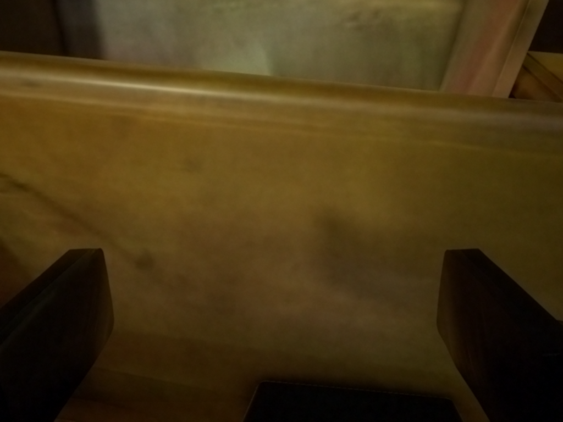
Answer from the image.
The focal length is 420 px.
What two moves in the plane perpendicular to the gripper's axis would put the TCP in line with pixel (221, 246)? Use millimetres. Left by 33 mm, then down by 52 mm
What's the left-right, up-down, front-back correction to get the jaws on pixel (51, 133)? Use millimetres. Left by 113 mm, then up by 15 mm, then forward by 116 mm
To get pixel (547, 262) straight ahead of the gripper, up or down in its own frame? Down
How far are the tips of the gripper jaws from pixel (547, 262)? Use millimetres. 187 mm
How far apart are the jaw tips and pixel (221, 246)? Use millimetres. 141 mm
